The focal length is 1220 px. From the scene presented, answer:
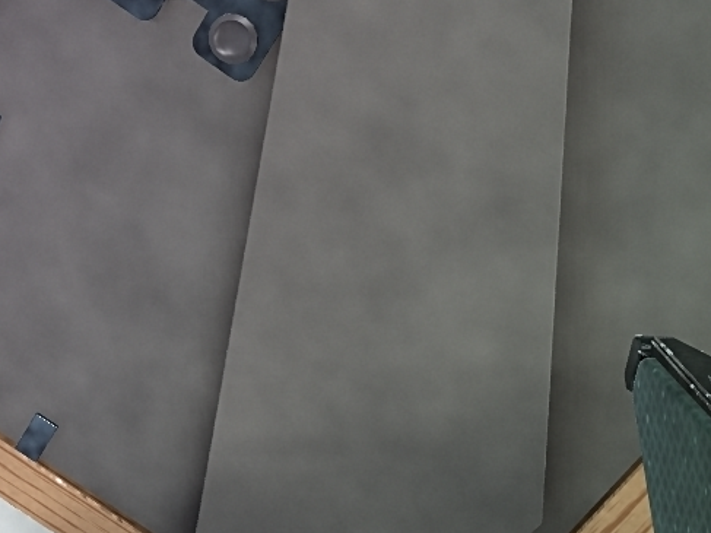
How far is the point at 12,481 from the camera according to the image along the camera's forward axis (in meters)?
0.178

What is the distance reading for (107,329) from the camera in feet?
0.550

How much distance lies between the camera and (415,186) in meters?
0.148

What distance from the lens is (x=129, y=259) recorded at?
163mm

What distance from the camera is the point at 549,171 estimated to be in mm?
145

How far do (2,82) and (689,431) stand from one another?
0.101m

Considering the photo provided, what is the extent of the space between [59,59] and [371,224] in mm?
45

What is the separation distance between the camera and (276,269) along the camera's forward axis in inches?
6.08

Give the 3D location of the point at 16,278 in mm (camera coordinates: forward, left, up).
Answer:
(167, 47, -2)

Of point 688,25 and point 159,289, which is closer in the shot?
point 688,25

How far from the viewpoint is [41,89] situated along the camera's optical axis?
157mm

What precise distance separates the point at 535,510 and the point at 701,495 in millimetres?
65

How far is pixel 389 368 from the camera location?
0.512 ft

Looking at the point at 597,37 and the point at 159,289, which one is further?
the point at 159,289

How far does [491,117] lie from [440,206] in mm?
12

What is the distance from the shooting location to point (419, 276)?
0.151 meters

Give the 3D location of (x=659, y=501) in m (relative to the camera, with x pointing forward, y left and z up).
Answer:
(0.105, -0.026, -0.020)

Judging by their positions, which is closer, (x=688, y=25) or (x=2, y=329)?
(x=688, y=25)

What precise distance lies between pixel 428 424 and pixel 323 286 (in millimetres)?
22

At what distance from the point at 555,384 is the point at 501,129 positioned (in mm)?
36

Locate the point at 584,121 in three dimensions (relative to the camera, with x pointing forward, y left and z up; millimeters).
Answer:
(147, -27, 17)
